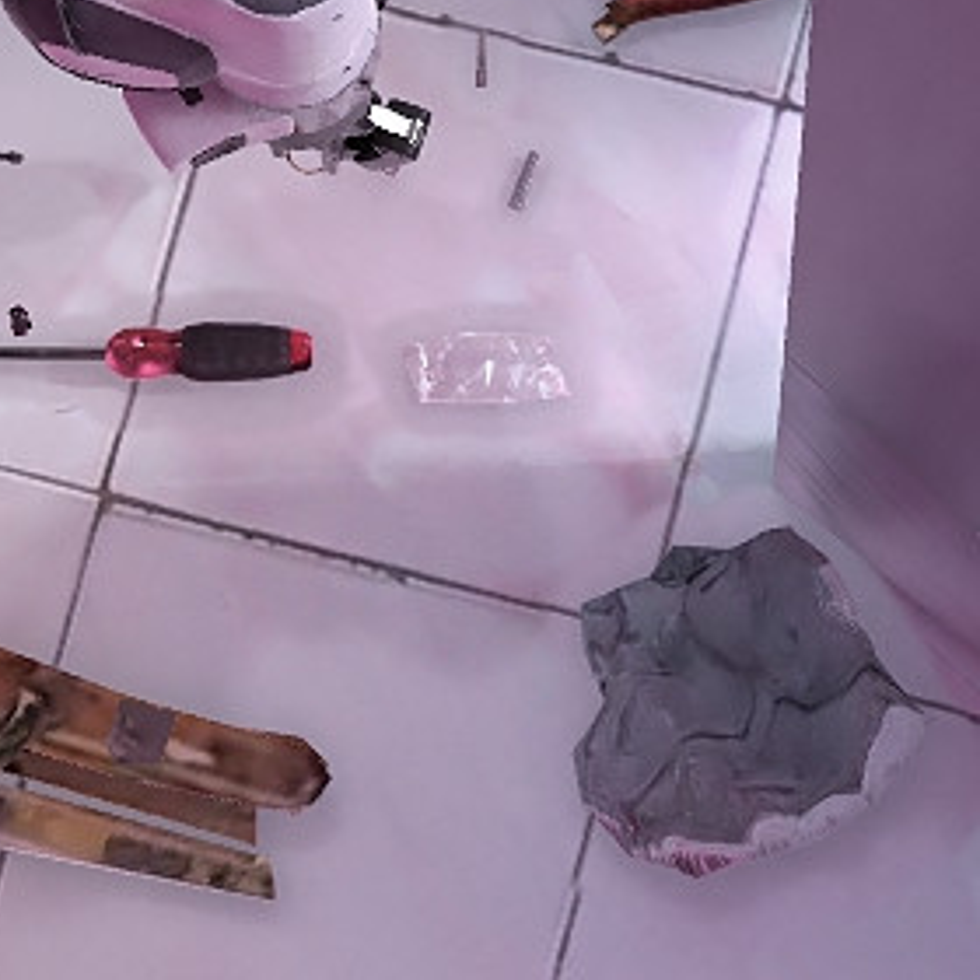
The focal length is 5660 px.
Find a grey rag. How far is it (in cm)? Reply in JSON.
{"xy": [775, 666], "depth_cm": 295.5}
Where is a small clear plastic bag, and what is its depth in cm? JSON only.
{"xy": [495, 362], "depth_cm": 303.7}
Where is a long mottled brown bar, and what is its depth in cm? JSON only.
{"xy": [33, 820], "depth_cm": 298.7}
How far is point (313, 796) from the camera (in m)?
2.96
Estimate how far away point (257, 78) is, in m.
2.73
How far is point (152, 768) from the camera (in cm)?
297.7
